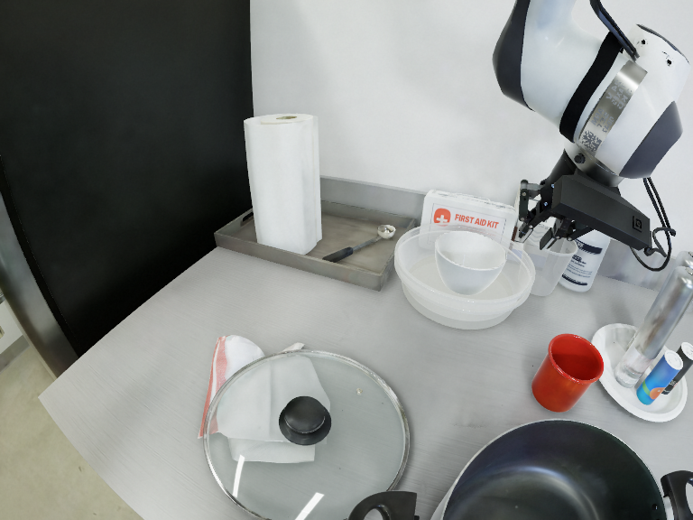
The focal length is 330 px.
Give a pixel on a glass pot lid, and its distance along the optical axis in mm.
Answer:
(354, 436), 339 mm

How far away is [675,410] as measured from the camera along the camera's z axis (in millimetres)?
304

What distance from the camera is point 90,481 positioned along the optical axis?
0.902 m

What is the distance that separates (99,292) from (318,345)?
17.64 inches

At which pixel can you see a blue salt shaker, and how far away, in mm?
(660, 371), 320 mm

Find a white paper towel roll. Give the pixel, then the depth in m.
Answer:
(291, 182), 0.613 m

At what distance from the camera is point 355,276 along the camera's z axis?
617mm

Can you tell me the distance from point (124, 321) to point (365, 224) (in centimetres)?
59.4

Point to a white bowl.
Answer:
(456, 256)

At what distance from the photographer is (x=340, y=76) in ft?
2.296

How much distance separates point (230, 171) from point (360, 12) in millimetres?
515

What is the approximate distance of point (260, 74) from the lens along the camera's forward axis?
77.1 cm

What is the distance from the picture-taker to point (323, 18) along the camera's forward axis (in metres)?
0.634

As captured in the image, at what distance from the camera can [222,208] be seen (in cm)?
82.9

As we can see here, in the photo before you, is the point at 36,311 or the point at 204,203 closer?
the point at 36,311

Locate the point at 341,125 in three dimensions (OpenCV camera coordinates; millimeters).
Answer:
(-12, -328, 765)

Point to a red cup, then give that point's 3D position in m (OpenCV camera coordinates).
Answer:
[567,355], at (0.329, 0.142, 0.407)

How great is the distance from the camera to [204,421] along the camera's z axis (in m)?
0.360

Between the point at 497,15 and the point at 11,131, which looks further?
the point at 497,15

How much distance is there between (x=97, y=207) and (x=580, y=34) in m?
0.724

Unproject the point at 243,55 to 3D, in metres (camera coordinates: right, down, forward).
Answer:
(-0.268, -0.529, 0.722)

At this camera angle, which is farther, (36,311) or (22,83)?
(36,311)
